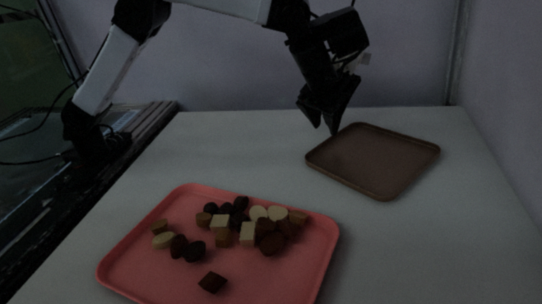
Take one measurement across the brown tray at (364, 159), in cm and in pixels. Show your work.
True size: about 19.8 cm
Edge pixels: (317, 145), (418, 176)
Size in pixels = sqrt((418 - 317)^2 + (176 - 145)^2) = 106 px
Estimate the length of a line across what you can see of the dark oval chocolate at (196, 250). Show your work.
True size: about 3.4 cm
Edge pixels: (182, 257), (205, 246)
Size in pixels = sqrt((205 - 182)^2 + (257 - 246)^2) = 25 px
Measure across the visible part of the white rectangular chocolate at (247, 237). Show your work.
True size: about 3.7 cm
Edge pixels: (247, 222), (247, 246)
Size in pixels = 246 - 222 = 24 px
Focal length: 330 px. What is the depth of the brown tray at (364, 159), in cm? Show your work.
Depth = focal length * true size / size in pixels = 330 * 19.8 / 106 = 61.6 cm
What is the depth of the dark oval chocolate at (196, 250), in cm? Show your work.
Depth = focal length * true size / size in pixels = 330 * 3.4 / 25 = 44.9 cm
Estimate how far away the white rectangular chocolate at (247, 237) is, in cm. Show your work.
Depth = focal length * true size / size in pixels = 330 * 3.7 / 24 = 50.9 cm
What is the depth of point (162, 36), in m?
0.921
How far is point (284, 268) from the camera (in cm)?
44.8
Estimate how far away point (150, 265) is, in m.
0.484
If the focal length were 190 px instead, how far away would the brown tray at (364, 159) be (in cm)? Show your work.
Depth = focal length * true size / size in pixels = 190 * 19.8 / 106 = 35.5 cm
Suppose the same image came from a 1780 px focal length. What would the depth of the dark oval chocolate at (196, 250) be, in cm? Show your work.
Depth = focal length * true size / size in pixels = 1780 * 3.4 / 25 = 242.1 cm
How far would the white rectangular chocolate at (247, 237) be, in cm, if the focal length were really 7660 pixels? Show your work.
Depth = focal length * true size / size in pixels = 7660 * 3.7 / 24 = 1180.9 cm
